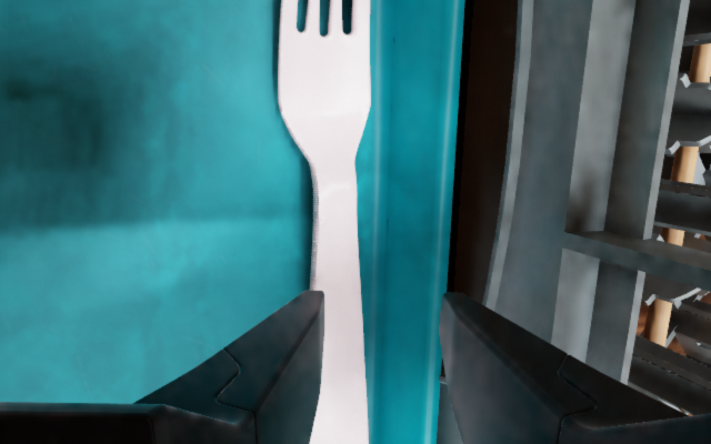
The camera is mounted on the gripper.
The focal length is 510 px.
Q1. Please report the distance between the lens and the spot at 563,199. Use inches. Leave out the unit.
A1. 4.2

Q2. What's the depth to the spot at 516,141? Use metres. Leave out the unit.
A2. 0.116

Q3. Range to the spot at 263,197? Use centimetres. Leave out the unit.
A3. 12.9

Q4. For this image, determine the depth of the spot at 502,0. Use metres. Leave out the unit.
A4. 0.138

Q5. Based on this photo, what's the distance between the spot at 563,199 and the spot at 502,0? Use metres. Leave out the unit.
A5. 0.064

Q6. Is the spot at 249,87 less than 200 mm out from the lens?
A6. Yes.

